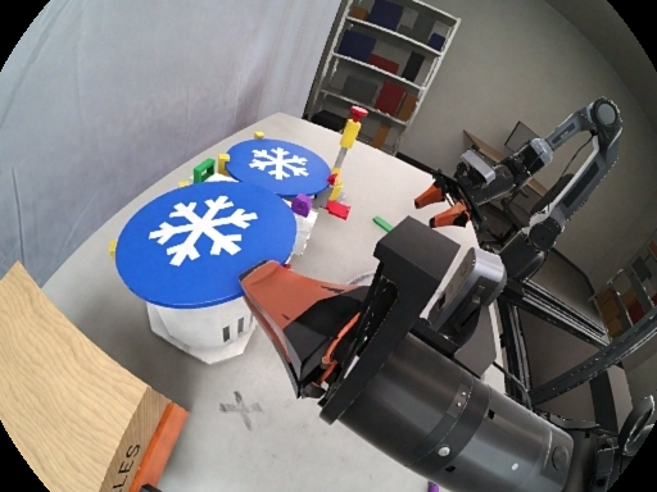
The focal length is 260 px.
Query: Tell me whether the spot at (488,400) is closer to the camera than the cover at (157,244).
Result: Yes.
Query: How far does the spot at (277,235) lie from the point of view of this shot? Answer in centimeters. Just the number.
Result: 18.3
Query: The spot at (407,237) further away than the spot at (207,258)?
Result: No.
